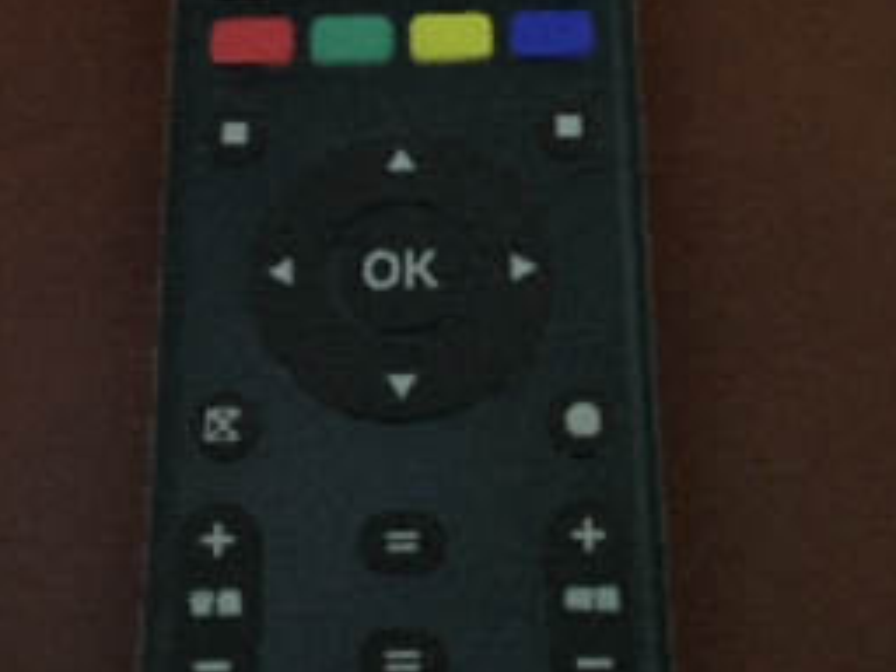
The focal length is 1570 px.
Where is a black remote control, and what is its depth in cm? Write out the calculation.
Pixel: (411, 505)
Edge pixels: (157, 269), (651, 269)
Apparent size = 651 - 157 = 494 px
True size ≈ 4.2 cm
Distance = focal length * true size / apparent size = 1570 * 4.2 / 494 = 13.3 cm
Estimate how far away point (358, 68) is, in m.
0.139
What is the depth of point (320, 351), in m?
0.128
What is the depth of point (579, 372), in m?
0.127
